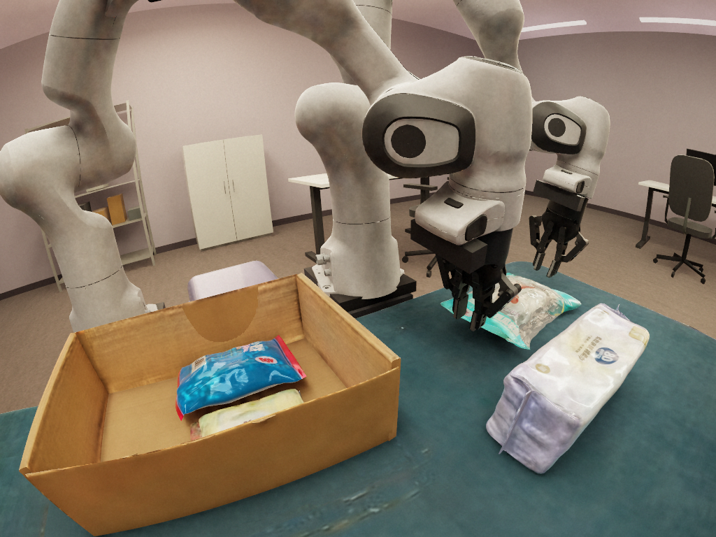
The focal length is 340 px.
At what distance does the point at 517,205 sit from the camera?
0.327m

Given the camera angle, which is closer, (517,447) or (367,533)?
(367,533)

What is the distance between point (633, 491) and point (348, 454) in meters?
0.310

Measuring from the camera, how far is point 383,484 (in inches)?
11.09

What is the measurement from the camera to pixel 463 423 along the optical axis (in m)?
0.347

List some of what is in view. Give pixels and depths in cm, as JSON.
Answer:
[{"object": "blue snack bag", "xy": [205, 389], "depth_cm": 35.6}]

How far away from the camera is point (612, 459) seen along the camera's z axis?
9.81 inches

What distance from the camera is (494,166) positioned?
301 millimetres

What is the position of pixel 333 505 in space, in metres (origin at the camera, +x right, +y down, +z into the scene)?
(-0.023, 0.223, 0.260)

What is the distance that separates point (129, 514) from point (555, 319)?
2.189ft

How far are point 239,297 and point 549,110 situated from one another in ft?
1.875

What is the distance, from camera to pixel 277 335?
0.507 m

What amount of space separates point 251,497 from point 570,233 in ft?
2.107

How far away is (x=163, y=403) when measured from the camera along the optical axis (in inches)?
15.04

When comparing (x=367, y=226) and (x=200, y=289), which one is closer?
(x=367, y=226)

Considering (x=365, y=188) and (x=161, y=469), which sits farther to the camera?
(x=365, y=188)

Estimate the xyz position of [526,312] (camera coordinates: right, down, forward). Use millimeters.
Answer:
(255, 67, 461)

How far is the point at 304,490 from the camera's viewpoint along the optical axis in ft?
0.909
